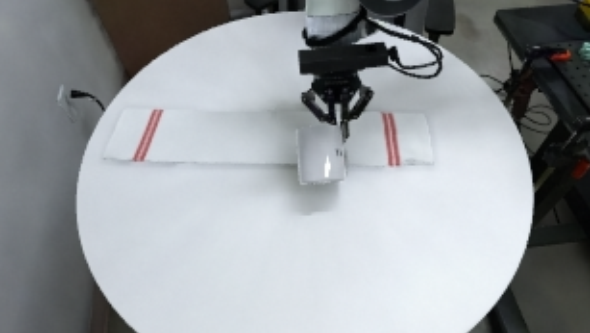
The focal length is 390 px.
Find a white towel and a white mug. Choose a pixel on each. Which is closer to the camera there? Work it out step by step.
White towel: at (229, 128), depth ≈ 84.3 cm
White mug: at (329, 158), depth ≈ 65.8 cm
Depths: 65.8 < 84.3
Closer: white mug
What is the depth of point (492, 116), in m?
0.86
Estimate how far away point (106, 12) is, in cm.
165.9
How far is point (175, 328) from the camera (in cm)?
58.9
